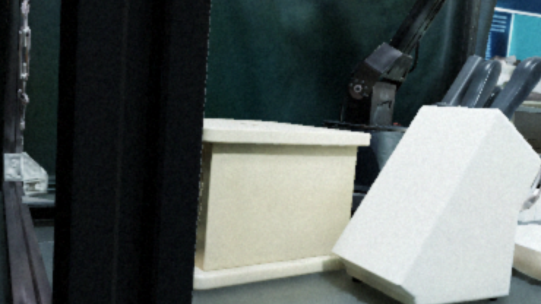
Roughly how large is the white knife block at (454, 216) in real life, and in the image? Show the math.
True span ~ 14.1 cm
Edge pixels: (401, 302), (512, 124)
Span in the image = sqrt((512 - 401)**2 + (302 - 124)**2) = 210 px
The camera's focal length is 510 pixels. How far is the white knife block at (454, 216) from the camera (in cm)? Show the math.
Distance from the camera = focal length * true span / span in the image = 510 * 14.1 / 210 = 34.2 cm
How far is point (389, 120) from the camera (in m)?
0.709
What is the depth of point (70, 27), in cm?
7.4
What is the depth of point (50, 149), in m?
0.659
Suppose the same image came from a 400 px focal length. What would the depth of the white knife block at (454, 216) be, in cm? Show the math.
Distance from the camera = focal length * true span / span in the image = 400 * 14.1 / 210 = 26.9 cm
